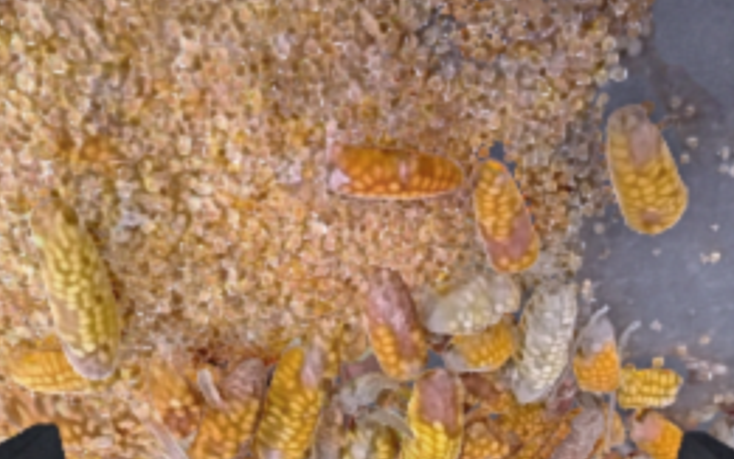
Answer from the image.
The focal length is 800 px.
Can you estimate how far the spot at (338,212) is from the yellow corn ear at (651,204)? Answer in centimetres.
18.1
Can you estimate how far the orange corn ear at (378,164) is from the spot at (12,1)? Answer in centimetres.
20.4
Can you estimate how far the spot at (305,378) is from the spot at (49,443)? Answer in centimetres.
38.0
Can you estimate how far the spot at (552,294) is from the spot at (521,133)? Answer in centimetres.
10.3
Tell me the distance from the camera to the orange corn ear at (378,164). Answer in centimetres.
44.8
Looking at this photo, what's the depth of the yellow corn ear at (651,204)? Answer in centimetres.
45.8
